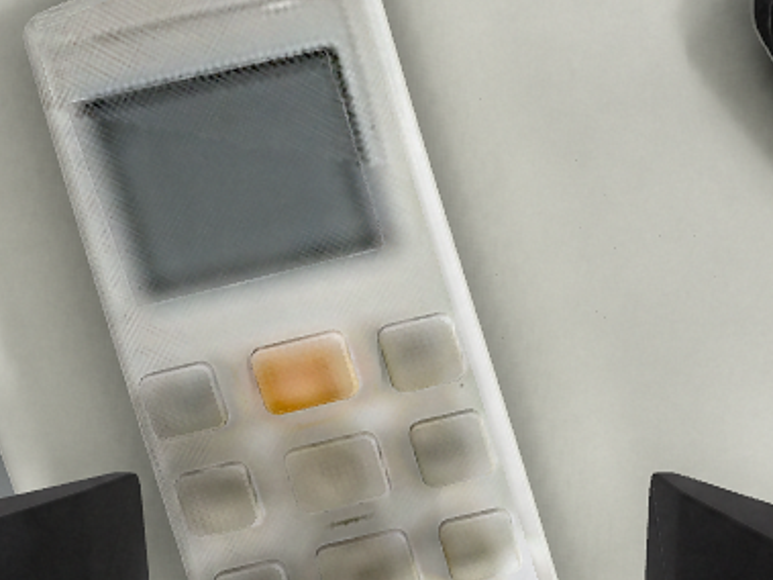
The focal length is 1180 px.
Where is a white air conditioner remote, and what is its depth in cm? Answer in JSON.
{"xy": [321, 321], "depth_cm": 14.1}
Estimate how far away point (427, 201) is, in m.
0.139
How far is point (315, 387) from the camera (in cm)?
14.1
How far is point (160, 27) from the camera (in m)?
0.134
